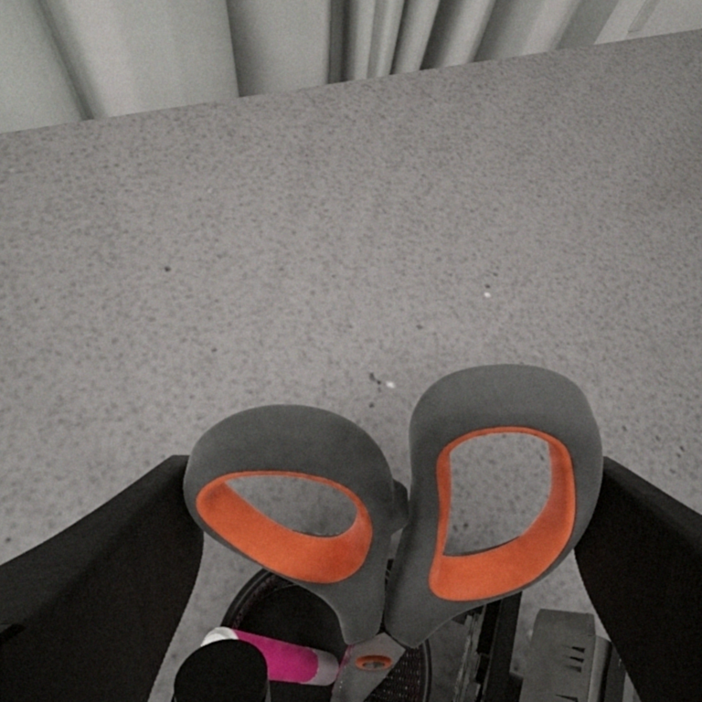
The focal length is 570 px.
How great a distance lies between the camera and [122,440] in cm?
36.4

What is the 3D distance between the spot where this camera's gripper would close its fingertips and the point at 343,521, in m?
0.258

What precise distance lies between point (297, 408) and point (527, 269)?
0.435 metres

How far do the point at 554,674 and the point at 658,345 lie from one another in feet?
1.197

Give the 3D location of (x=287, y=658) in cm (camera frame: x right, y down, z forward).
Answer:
(-2.8, 13.5, 25.0)

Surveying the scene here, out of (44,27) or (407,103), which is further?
(407,103)

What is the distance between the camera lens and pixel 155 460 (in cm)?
36.2

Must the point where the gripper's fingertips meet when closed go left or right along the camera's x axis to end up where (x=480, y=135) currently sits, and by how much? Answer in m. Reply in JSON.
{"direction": "right", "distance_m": 0.121}

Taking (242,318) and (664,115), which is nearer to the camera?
(242,318)

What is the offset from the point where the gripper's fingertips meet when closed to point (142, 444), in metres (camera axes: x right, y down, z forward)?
(-0.142, 0.030, 0.246)

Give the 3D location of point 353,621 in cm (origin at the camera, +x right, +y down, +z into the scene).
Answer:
(0.1, 6.6, 13.8)

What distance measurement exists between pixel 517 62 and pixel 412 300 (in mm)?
361

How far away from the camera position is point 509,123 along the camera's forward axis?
0.581 metres

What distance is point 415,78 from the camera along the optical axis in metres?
0.590

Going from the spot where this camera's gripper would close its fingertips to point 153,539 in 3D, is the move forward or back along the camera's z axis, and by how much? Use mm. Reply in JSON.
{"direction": "back", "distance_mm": 25}

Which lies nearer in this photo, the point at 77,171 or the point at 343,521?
the point at 343,521

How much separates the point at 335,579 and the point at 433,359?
32.0 cm

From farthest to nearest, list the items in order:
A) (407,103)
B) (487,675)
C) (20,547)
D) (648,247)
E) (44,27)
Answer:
(407,103) > (648,247) > (44,27) > (20,547) > (487,675)

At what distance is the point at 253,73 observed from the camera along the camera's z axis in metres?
0.575

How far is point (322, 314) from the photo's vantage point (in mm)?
434

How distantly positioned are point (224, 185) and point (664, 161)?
45.6 centimetres

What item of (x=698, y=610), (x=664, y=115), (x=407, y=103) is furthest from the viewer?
(x=664, y=115)

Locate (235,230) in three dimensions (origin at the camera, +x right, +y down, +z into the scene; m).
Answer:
(-0.093, -0.097, 0.458)

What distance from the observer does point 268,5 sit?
0.510 m

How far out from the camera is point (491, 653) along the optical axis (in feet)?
0.832

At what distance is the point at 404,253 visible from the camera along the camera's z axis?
1.564 feet
